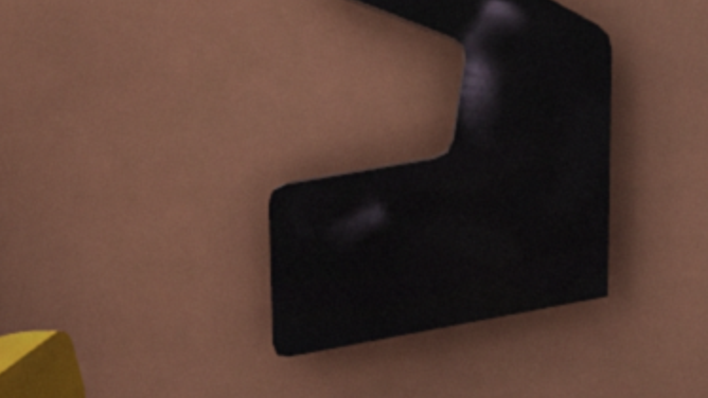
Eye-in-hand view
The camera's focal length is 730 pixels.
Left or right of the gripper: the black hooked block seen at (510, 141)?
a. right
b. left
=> a. right
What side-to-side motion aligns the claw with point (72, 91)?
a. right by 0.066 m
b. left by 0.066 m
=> b. left by 0.066 m
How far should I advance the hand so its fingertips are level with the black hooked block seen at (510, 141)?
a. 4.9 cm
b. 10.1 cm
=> a. 4.9 cm
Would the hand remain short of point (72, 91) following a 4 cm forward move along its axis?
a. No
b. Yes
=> b. Yes
